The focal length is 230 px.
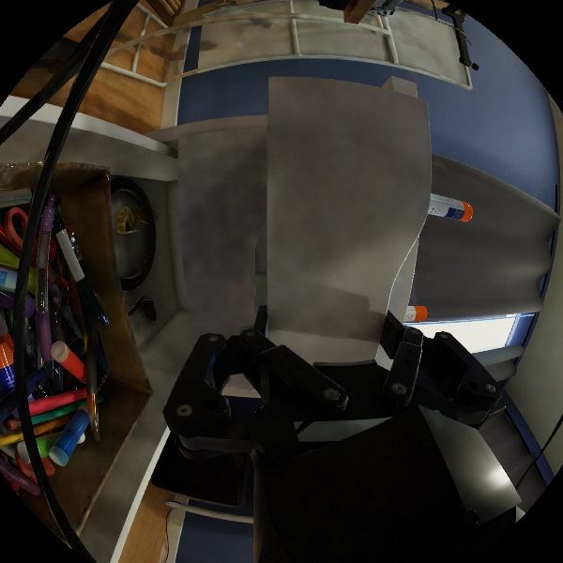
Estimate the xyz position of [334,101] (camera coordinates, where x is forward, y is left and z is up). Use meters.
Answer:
(0.100, -0.030, 0.102)

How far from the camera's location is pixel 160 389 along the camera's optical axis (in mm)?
261

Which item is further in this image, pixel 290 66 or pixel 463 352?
pixel 290 66

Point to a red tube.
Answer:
[75,369]

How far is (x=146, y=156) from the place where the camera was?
197 mm

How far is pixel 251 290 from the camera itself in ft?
0.80

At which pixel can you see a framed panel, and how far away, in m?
(303, 34), 0.503 m

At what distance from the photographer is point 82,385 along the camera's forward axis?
0.494 ft

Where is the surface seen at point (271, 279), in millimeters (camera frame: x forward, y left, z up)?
(135, 6, 1)

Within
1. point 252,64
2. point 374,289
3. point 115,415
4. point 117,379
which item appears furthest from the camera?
point 252,64

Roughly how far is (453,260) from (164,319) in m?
1.14

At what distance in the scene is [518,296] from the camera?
0.92 metres

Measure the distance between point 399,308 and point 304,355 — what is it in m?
0.15

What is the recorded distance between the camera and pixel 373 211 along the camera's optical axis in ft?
0.39

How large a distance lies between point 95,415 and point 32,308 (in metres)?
0.10

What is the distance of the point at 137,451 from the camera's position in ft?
0.53

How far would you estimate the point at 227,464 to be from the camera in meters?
0.80

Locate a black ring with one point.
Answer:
[116, 185]

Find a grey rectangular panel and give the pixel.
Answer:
[348, 161]

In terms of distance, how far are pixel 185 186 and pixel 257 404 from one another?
1389mm

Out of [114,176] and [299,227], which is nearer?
[299,227]
